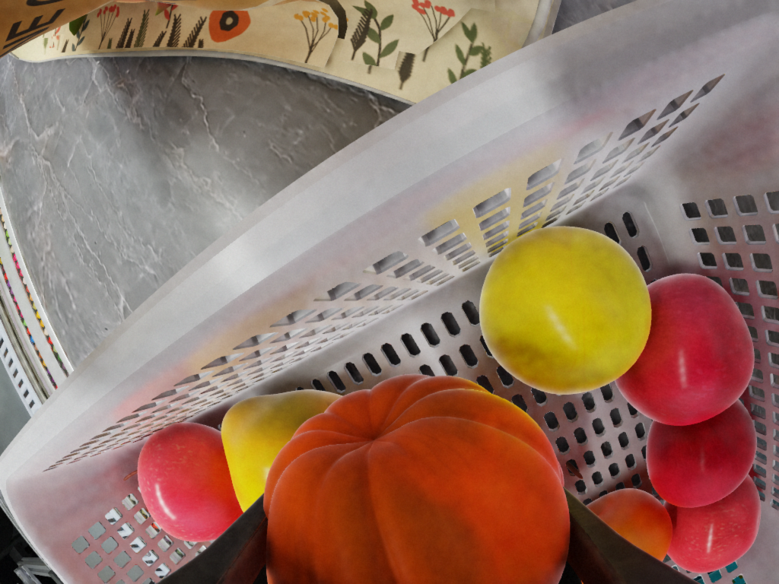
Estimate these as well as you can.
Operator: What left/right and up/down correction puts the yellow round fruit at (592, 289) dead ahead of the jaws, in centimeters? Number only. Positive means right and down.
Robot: [4.6, -5.2]
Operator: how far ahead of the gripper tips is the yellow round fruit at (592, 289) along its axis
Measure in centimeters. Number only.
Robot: 2.2
